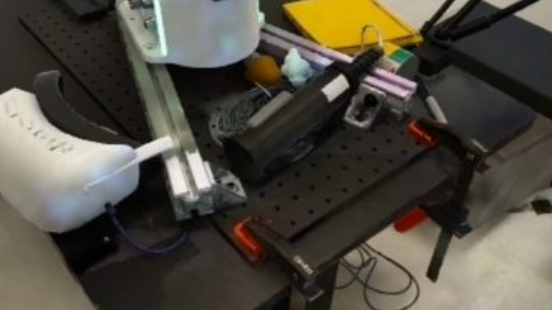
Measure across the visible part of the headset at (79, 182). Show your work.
Physical size ≈ 11.6 cm
Edge pixels: (51, 231), (110, 129)
Size in the image = √((110 − 51)² + (231 − 129)²) = 118 px
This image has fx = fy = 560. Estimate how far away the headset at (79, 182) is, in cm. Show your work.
Depth = focal length × physical size ÷ size in the image = 560 × 11.6 ÷ 118 = 55.1 cm
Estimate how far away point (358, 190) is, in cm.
61.6
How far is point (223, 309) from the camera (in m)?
0.515
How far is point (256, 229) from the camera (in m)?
0.542
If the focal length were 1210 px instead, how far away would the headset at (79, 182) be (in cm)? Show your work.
Depth = focal length × physical size ÷ size in the image = 1210 × 11.6 ÷ 118 = 118.9 cm
